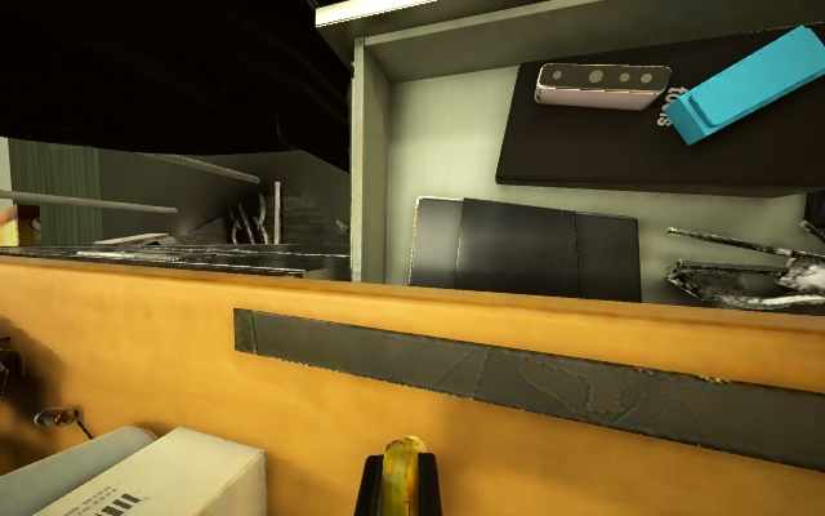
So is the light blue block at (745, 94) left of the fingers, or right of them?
right
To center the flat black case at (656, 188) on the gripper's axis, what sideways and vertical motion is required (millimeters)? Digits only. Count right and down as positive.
(201, -128)
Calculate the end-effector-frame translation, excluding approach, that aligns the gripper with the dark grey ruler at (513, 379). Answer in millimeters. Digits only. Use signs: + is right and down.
(48, -24)
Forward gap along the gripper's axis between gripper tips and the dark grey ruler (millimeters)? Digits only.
23
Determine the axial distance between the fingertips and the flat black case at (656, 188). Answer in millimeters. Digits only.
125
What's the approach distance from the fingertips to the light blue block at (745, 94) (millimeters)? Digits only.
77
